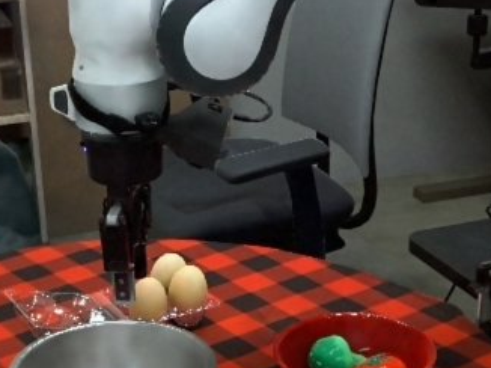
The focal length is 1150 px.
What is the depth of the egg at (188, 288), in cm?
130.3
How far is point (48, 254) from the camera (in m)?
1.535
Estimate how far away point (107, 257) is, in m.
1.082
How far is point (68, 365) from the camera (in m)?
1.168
